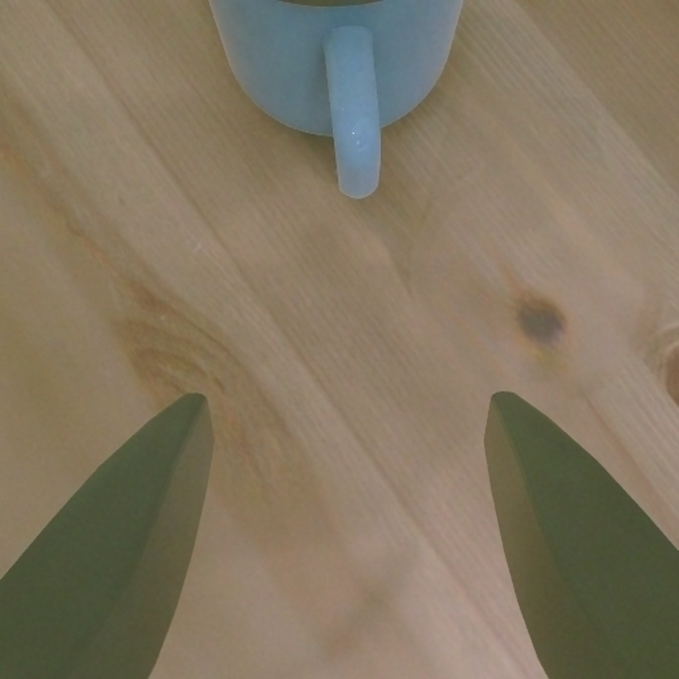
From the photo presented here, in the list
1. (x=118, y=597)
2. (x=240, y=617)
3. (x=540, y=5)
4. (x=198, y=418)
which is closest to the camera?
(x=118, y=597)

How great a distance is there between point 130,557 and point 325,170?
0.165 metres

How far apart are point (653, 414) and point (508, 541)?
0.431ft

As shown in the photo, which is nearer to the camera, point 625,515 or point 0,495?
point 625,515

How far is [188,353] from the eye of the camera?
0.659 feet

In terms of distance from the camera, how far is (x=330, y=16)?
144mm

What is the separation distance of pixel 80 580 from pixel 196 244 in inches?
6.02

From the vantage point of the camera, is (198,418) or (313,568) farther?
(313,568)

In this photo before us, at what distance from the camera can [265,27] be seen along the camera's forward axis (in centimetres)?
15.5

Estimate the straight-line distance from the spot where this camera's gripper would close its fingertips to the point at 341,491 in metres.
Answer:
0.098

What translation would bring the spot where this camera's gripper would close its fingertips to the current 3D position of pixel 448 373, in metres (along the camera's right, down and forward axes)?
(0.037, -0.006, 0.097)

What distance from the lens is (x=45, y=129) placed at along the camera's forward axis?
21.3 cm

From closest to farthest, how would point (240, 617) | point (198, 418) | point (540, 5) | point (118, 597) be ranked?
point (118, 597) → point (198, 418) → point (240, 617) → point (540, 5)

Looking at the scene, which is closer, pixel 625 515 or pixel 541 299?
pixel 625 515

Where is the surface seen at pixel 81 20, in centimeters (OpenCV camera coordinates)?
(-9.5, -11.7, 21.8)

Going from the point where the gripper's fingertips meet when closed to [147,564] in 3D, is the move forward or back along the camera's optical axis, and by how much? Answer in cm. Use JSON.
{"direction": "back", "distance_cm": 2.8}

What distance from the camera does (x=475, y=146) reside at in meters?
0.209

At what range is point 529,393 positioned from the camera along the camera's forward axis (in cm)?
19.7

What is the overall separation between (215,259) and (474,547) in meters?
0.129

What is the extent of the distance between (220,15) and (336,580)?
174 mm

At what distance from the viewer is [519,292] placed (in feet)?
0.663

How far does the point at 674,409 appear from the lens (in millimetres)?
196

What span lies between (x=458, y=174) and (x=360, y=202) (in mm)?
36

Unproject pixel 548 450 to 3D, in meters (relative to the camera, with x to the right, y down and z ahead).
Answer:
(0.029, 0.015, 0.083)

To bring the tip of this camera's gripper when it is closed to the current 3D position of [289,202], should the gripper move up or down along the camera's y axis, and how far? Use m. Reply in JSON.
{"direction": "up", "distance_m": 0.066}

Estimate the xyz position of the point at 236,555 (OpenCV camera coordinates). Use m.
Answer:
(-0.033, 0.070, 0.192)

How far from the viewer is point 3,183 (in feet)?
0.689
